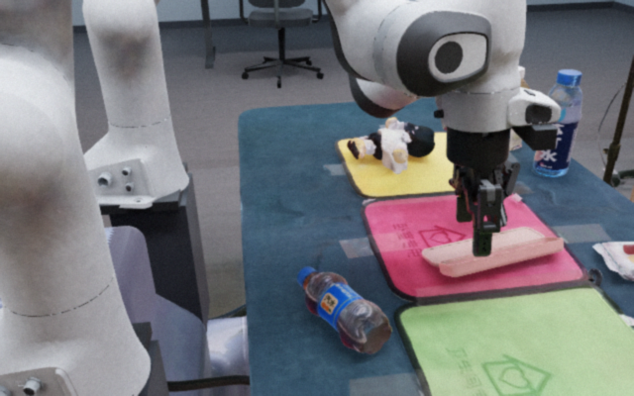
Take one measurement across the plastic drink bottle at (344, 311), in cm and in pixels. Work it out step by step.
Physical span: about 5.2 cm
Opposite edges: (331, 325), (360, 296)
Span in the image = sqrt((360 - 331)^2 + (325 - 296)^2) = 41 px
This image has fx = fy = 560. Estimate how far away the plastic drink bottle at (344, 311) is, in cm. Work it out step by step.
Depth = focal length * physical span / span in the image = 560 * 5.2 / 41 = 71.0 cm
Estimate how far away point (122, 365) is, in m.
0.614
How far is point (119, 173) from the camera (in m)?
1.010
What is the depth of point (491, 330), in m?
0.727
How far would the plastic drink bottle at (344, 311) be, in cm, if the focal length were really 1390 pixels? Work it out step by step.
Depth = focal length * physical span / span in the image = 1390 * 5.2 / 41 = 176.3 cm
